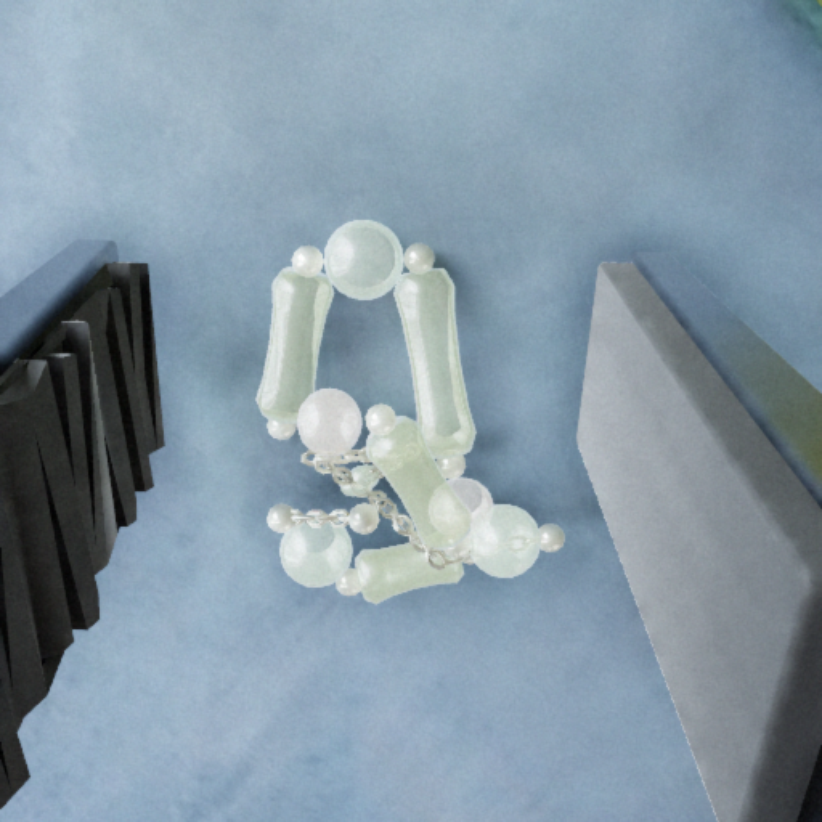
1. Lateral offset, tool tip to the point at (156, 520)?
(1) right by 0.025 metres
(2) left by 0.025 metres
(2)
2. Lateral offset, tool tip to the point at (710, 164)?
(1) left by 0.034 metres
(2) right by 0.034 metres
(2)
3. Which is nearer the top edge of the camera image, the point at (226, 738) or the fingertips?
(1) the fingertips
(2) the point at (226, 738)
(1)
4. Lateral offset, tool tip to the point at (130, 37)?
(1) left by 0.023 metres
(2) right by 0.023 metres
(1)
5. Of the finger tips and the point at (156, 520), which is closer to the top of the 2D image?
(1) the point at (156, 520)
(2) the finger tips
(2)
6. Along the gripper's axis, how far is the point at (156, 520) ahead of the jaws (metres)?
0.005 metres
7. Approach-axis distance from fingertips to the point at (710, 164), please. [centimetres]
1.1 centimetres
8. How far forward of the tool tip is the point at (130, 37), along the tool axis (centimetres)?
1.5 centimetres
